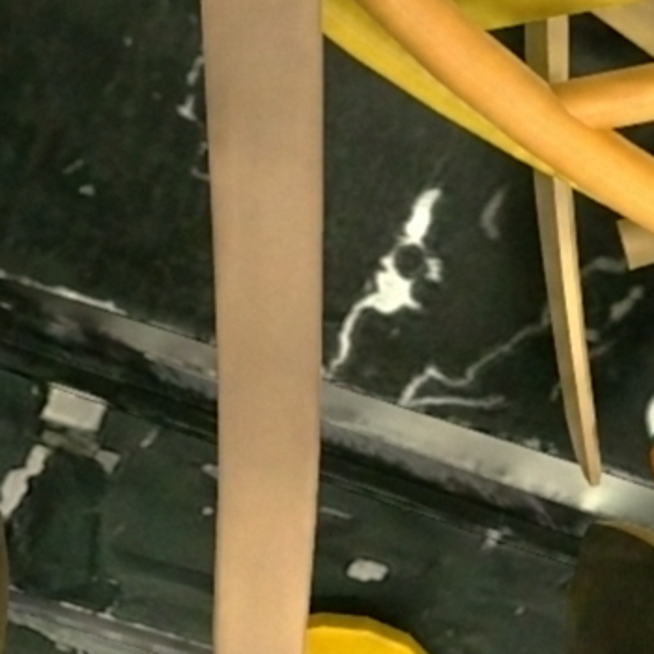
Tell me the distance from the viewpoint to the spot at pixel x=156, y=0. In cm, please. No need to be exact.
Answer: approximately 21cm
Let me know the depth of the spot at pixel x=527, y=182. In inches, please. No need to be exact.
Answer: approximately 9in
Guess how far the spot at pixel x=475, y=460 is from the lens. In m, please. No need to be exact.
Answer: approximately 0.28m
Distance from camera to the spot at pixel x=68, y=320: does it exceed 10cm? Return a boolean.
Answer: true
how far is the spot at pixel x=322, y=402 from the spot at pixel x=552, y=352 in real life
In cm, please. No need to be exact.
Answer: approximately 5cm
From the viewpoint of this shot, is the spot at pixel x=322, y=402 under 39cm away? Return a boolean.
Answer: true
